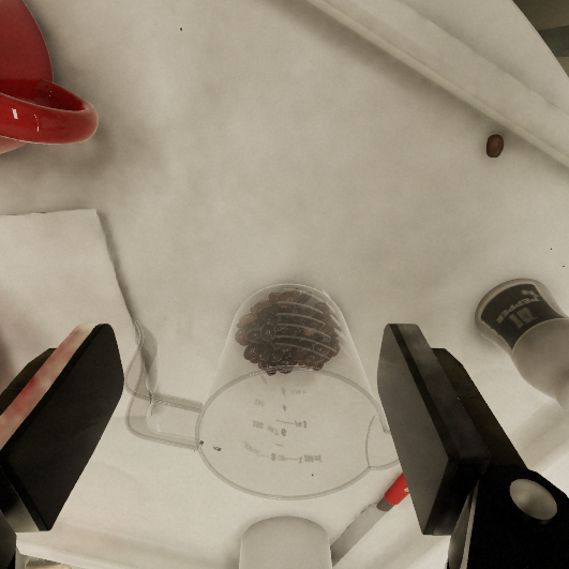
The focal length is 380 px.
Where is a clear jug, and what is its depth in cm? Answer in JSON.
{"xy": [265, 434], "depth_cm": 20.6}
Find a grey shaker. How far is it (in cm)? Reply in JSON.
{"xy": [534, 313], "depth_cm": 19.7}
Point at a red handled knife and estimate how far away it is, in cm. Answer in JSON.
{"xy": [390, 496], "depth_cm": 30.3}
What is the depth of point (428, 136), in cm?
18.1
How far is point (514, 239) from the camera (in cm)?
20.6
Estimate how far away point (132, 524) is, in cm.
33.5
